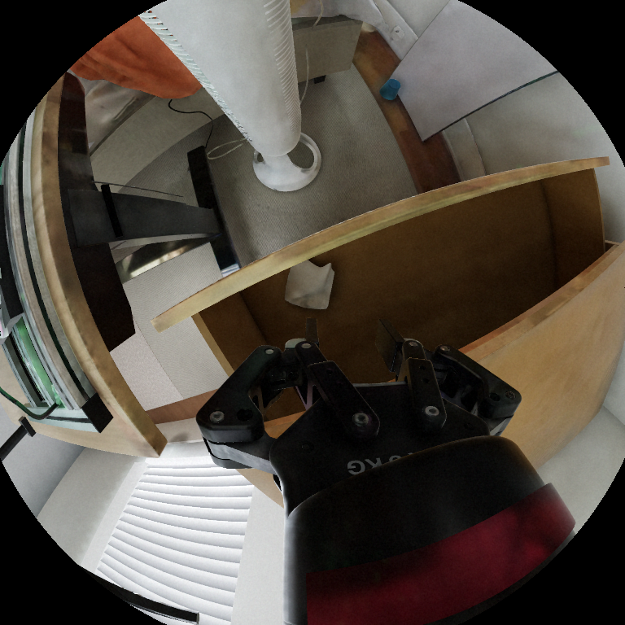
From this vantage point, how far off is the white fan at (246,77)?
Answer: That's 17.5 centimeters.
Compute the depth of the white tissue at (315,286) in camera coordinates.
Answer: It's about 36.1 centimeters away.
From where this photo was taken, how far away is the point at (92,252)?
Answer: 21.5 centimeters from the camera.
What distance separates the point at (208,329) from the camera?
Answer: About 25.1 centimeters.
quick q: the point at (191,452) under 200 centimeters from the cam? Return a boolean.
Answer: True
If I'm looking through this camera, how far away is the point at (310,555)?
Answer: 2.7 centimeters, roughly.
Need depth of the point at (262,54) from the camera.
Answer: Around 14.3 centimeters.
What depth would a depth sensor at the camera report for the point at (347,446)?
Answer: 6.5 centimeters from the camera.
